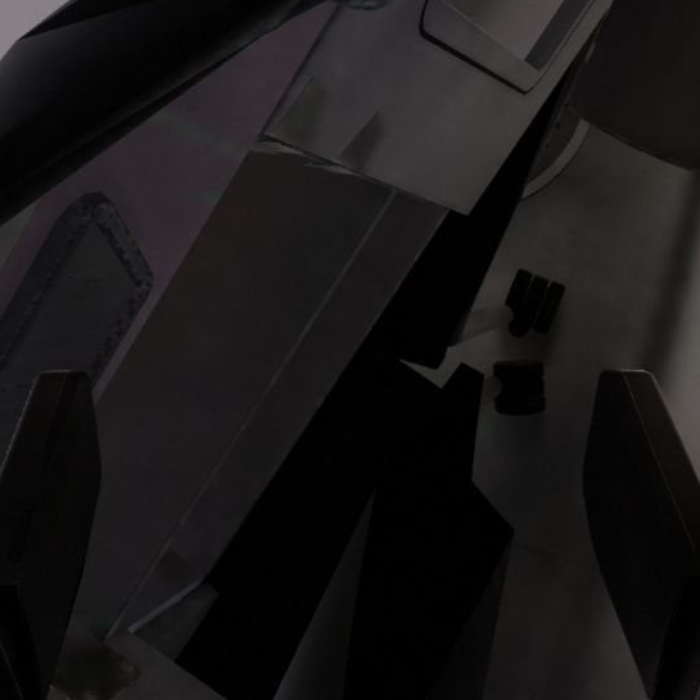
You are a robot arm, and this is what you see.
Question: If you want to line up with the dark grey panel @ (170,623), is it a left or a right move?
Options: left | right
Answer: left

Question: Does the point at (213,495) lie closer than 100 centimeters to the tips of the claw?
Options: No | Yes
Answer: Yes

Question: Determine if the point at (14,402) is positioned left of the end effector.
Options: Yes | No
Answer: Yes

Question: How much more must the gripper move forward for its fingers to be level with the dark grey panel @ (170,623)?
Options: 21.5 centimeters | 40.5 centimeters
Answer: 21.5 centimeters

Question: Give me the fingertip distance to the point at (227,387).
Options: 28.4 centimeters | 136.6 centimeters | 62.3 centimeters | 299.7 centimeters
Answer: 28.4 centimeters

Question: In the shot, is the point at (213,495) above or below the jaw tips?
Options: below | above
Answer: below

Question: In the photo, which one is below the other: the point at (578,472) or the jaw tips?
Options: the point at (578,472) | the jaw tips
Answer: the point at (578,472)

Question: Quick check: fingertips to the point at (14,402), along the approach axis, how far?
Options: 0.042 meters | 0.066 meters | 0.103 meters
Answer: 0.042 meters

